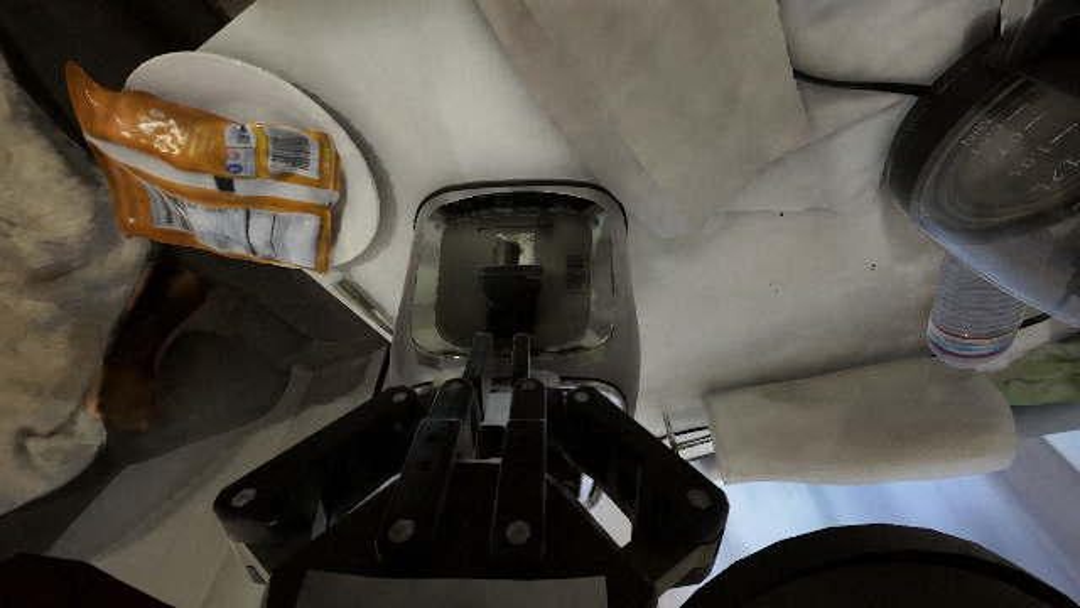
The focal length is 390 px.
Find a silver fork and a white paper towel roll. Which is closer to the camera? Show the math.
Silver fork: pixel (341, 287), depth ~ 38.6 cm
White paper towel roll: pixel (898, 414), depth ~ 43.0 cm
Compare the depths: 38.6 < 43.0
Answer: silver fork
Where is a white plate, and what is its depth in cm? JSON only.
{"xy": [353, 232], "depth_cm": 33.6}
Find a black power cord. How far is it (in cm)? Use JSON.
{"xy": [910, 88], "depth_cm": 26.2}
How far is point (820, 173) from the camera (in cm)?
30.9
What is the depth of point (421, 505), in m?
0.090
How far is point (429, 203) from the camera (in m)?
0.293
